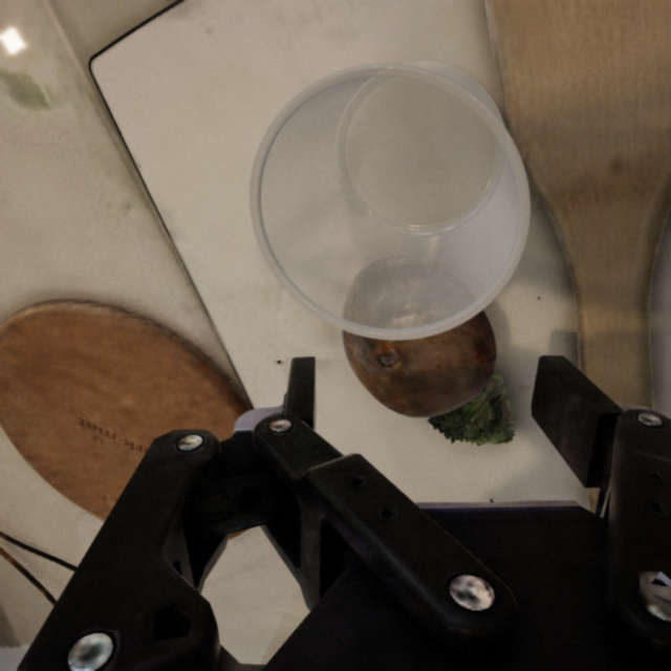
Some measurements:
Between the small clear cup located at (397, 218) and point (360, 585), what's the distance (m)? about 0.140 m
Let me know the depth of the small clear cup located at (397, 218). I need it in m. about 0.195 m
How far is point (360, 585) from where the picture was taken (m)? about 0.082 m
Is point (114, 507) less than 0.06 m away from where the picture was taken? Write 1 for yes and 0 for no. 0
Which is nearer to the camera, would you say: point (567, 42) or point (193, 123)? point (567, 42)
What distance is point (534, 397) from the camera at (m)? about 0.167 m
